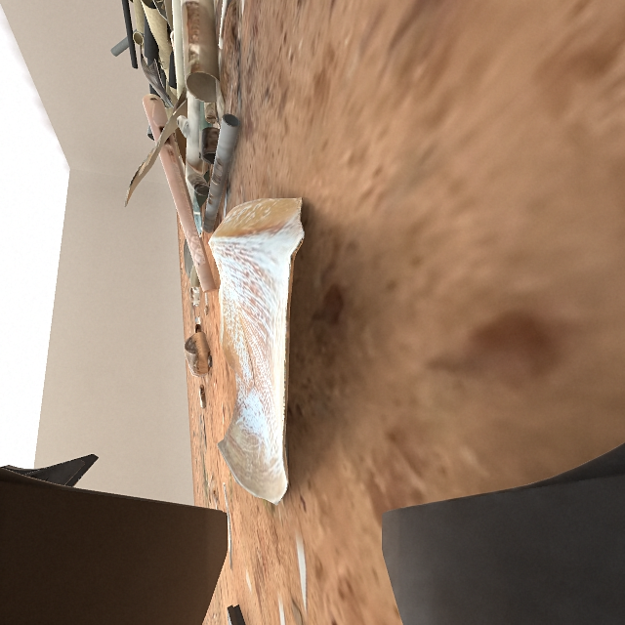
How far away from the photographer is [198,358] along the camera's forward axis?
2.303ft

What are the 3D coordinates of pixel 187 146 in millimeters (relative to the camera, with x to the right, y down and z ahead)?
(-257, -342, 532)

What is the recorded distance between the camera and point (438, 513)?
4.2 cm

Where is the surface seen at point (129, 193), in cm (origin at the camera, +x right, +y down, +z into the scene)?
(-29.3, -19.0, 41.2)

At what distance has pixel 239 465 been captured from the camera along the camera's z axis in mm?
314

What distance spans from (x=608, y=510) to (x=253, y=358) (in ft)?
0.855

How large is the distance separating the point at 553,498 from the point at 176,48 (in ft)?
2.464

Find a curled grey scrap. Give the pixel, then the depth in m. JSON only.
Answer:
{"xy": [158, 87], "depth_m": 0.639}

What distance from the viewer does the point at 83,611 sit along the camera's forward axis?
0.096 ft

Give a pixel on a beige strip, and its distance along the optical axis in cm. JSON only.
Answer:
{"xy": [152, 158], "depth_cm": 46.6}

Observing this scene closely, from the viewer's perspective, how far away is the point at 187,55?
1.167ft

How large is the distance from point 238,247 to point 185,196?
1.548 ft

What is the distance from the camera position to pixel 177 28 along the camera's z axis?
44.7 cm

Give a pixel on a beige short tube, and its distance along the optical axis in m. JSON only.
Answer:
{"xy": [203, 18], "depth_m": 0.357}

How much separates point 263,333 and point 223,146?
0.276m

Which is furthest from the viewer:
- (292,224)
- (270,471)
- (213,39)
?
(213,39)

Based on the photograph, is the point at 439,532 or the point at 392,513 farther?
the point at 392,513

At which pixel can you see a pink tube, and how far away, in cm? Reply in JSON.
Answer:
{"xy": [197, 252], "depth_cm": 53.7}

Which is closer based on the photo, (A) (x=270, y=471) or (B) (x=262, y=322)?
(B) (x=262, y=322)

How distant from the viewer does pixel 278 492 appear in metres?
0.191

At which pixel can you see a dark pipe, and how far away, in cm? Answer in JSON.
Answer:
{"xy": [213, 142], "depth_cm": 36.2}

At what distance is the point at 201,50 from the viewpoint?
354 mm
